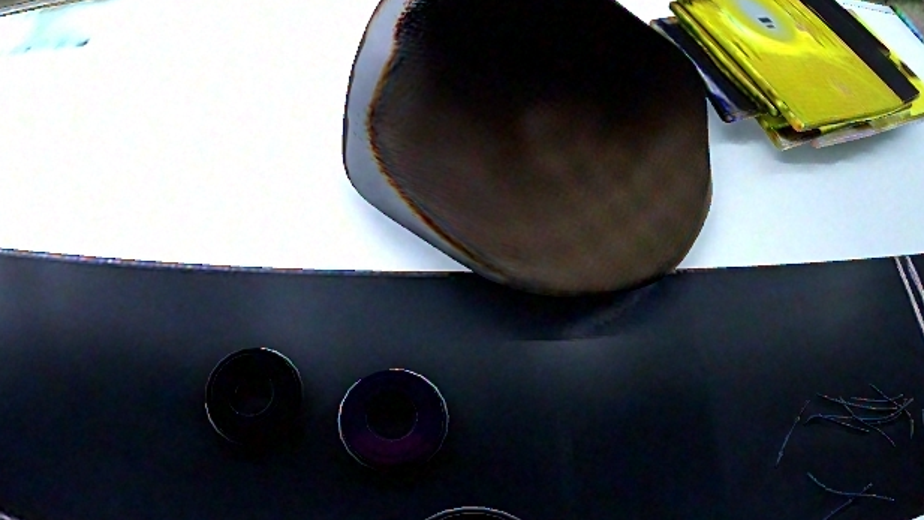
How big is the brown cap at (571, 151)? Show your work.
Actual size ≈ 22.4 cm
Opposite edges: (368, 19), (699, 234)
Size in the image = sqrt((699 - 368)^2 + (234 - 19)^2) = 395 px
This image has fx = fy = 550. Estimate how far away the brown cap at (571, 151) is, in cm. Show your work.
Depth = focal length * actual size / size in the image = 550 * 22.4 / 395 = 31.2 cm
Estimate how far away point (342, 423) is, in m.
0.233
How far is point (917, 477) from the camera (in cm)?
21.2
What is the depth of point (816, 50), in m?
0.395
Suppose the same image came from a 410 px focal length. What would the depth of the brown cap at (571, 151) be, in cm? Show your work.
Depth = focal length * actual size / size in the image = 410 * 22.4 / 395 = 23.3 cm
